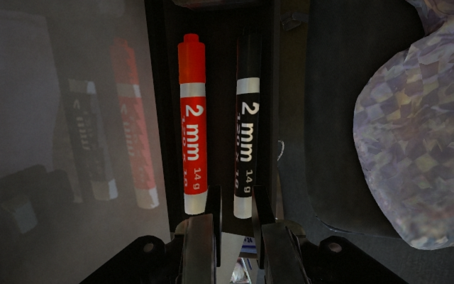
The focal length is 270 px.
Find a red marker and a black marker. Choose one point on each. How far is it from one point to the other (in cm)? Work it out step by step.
Red marker: at (195, 76), depth ≈ 17.1 cm
Black marker: at (246, 136), depth ≈ 17.0 cm
Gap in the image plane ≈ 4.9 cm
Depth gap = 17.1 - 17.0 = 0.1 cm
Total distance = sqrt(gap in the image plane^2 + depth gap^2) = sqrt(4.9^2 + 0.1^2) = 4.9 cm
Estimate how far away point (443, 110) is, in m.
0.269
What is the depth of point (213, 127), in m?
0.195
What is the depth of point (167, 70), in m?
0.189
